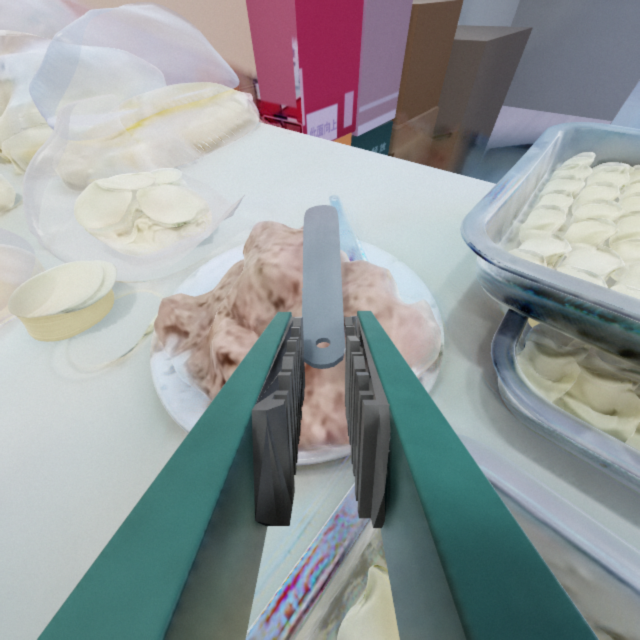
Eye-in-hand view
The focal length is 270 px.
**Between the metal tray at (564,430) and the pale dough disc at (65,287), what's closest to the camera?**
The metal tray.

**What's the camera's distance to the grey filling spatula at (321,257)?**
13.4 centimeters.

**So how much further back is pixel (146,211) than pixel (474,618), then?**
26.7 centimeters.

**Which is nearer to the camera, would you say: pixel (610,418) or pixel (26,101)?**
Pixel (610,418).

